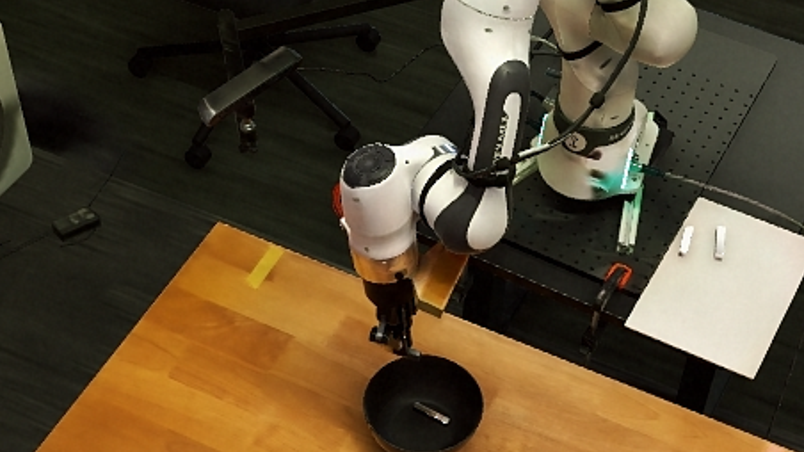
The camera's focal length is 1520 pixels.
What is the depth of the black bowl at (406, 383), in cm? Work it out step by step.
Real span ~ 17.2 cm
Opposite edges: (362, 408), (483, 408)
Apparent span = 483 - 362 = 121 px
Distance = focal length * real span / apparent span = 1520 * 17.2 / 121 = 216.1 cm
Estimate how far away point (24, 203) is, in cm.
347.7
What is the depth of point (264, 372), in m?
2.26
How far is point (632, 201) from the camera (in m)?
2.37
